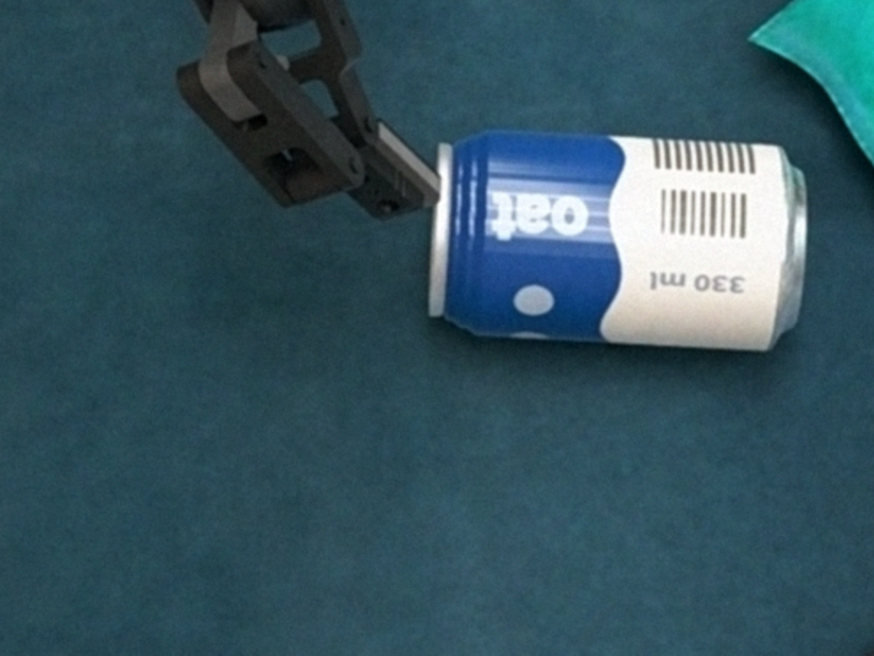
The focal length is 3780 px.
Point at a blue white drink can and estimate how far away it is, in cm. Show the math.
Location: (736, 266)
Endpoints: (432, 229), (806, 250)
Size in the image = sqrt((806 - 432)^2 + (250 - 229)^2) = 375 px
Real size ≈ 11.6 cm
Distance = focal length * real size / size in the image = 3780 * 11.6 / 375 = 116.9 cm
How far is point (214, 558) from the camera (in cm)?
116.2
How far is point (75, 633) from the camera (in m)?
1.14
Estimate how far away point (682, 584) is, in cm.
116.6
